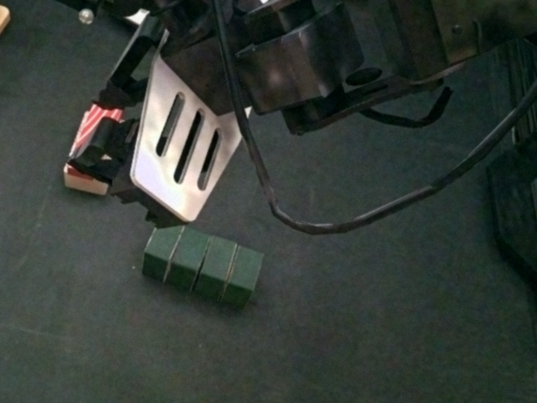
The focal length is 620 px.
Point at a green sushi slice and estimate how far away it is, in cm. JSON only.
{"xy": [192, 247], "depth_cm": 48.9}
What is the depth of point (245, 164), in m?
0.588
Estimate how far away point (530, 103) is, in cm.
22.1
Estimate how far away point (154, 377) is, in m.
0.471
